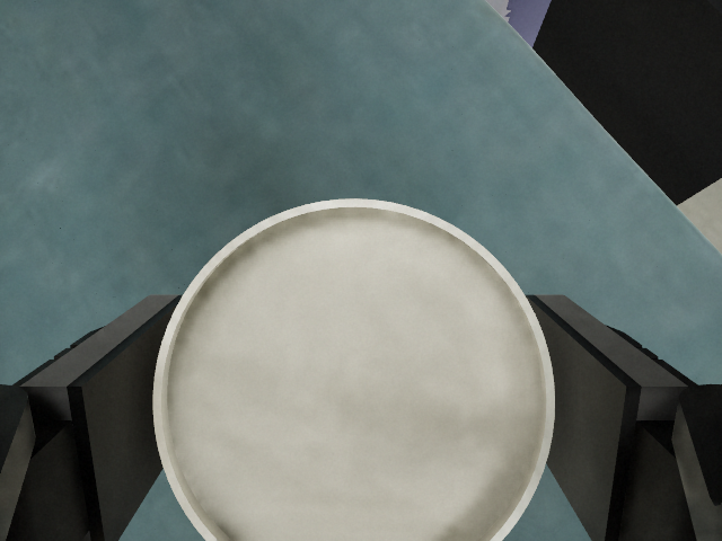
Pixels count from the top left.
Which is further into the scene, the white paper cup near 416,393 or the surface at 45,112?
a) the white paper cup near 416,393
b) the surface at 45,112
b
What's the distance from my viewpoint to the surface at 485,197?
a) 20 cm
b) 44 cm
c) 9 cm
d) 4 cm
a
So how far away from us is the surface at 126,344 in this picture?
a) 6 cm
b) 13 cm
a
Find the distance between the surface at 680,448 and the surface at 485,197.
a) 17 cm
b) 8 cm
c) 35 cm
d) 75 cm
a
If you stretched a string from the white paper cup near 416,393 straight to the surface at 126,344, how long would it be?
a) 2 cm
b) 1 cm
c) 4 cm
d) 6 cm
c
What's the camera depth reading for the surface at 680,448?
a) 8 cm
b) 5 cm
b
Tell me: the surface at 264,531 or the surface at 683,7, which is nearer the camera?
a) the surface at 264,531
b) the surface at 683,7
a
